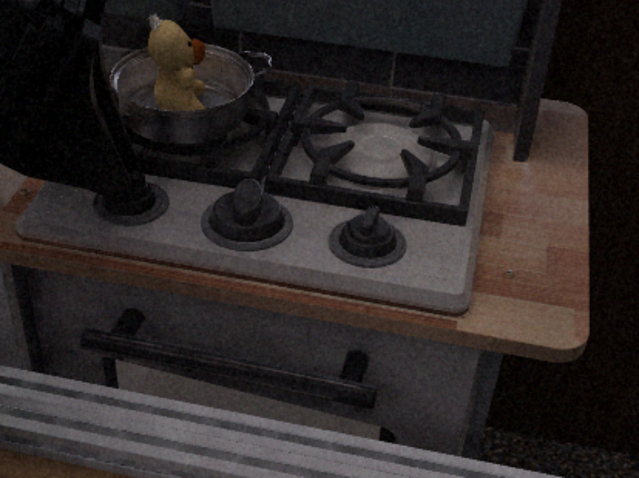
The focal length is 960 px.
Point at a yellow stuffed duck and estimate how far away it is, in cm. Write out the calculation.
Location: (176, 91)
Edge pixels: (154, 62), (200, 62)
Span in pixels = 200 - 154 = 46 px
Physical span: about 3.1 cm
Distance = focal length * physical span / span in pixels = 960 * 3.1 / 46 = 64.7 cm
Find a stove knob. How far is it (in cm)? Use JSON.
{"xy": [142, 201], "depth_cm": 61.8}
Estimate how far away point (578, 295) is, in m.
0.598
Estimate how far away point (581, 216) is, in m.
0.660
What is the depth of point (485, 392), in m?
0.618
